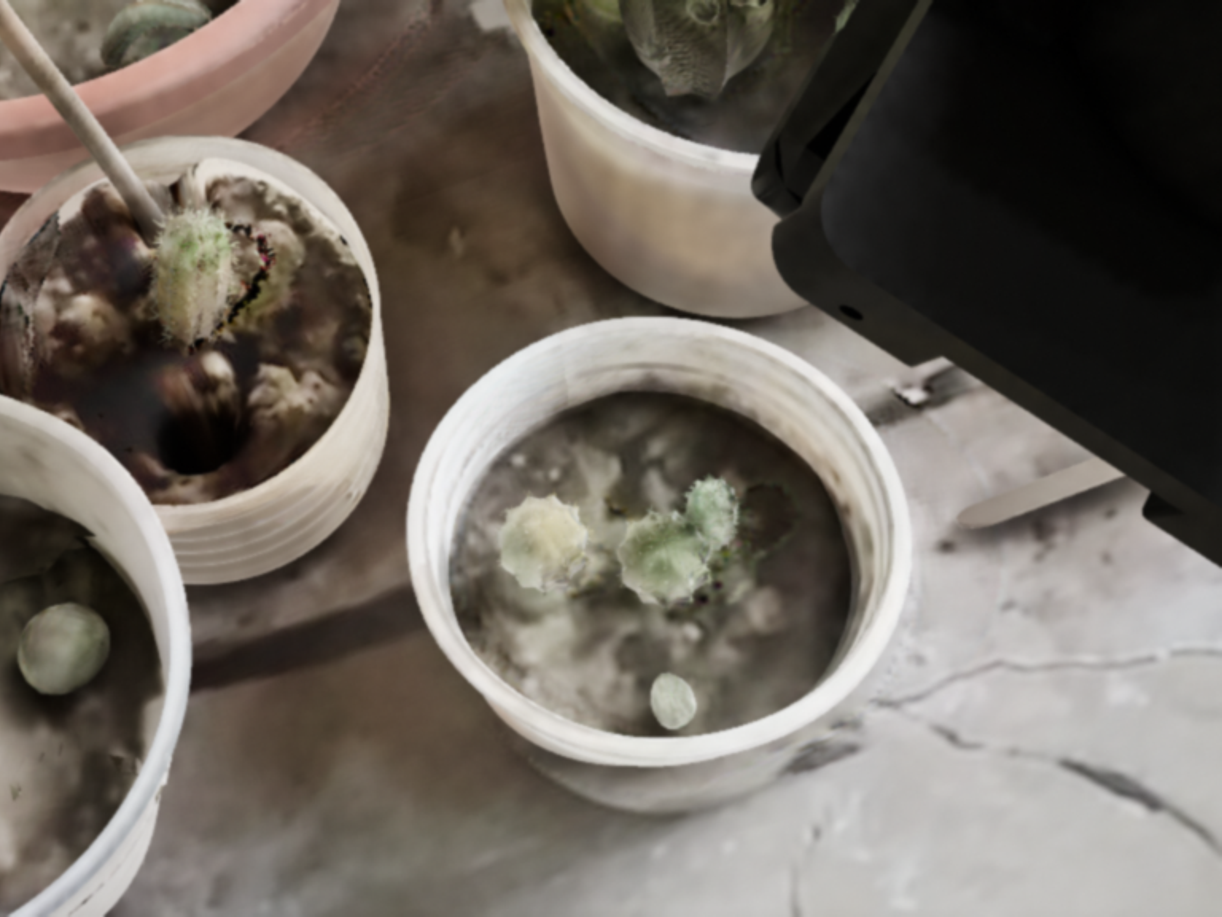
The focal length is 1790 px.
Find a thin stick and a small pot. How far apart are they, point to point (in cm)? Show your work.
Thin stick: pixel (134, 196), depth ≈ 37.3 cm
Small pot: pixel (210, 304), depth ≈ 36.5 cm
Difference across the image ≈ 2.9 cm
Depth difference = 37.3 - 36.5 = 0.8 cm
Total distance = √(difference across the image² + depth difference²) = √(2.9² + 0.8²) = 3.0 cm
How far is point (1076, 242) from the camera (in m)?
0.16
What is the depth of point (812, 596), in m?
0.36
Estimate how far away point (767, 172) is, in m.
0.19
